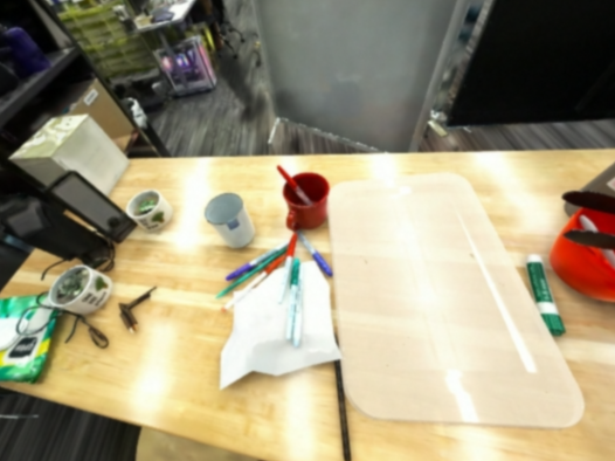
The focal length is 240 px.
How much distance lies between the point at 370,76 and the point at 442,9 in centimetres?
39.9

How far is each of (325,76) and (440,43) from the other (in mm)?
644

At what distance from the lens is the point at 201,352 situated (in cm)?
36.9

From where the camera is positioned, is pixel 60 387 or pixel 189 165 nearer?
pixel 60 387

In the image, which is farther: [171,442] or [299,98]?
[299,98]

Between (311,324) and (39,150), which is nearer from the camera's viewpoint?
(311,324)

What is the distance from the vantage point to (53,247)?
38.8 centimetres

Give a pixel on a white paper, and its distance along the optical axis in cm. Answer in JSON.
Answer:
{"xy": [263, 316], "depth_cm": 39.4}

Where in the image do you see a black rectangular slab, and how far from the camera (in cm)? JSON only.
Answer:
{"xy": [94, 214], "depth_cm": 44.4}

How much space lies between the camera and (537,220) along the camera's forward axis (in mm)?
467

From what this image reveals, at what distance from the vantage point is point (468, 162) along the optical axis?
559 millimetres

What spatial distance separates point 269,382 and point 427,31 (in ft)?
4.748

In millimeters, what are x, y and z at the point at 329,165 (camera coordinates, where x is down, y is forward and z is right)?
(-155, 590, 45)

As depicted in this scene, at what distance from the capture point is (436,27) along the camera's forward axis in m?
1.092

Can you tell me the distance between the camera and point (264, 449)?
300 millimetres

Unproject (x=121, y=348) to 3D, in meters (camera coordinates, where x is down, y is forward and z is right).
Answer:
(0.209, 0.378, -0.332)

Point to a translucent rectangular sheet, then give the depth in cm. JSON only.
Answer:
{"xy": [388, 303], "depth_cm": 38.0}

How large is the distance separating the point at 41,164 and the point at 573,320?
102.3cm

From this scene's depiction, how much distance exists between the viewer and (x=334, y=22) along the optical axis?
1.292 meters

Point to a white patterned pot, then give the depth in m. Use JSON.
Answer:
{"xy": [88, 282], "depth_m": 0.407}

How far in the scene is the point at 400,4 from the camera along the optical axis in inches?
43.30
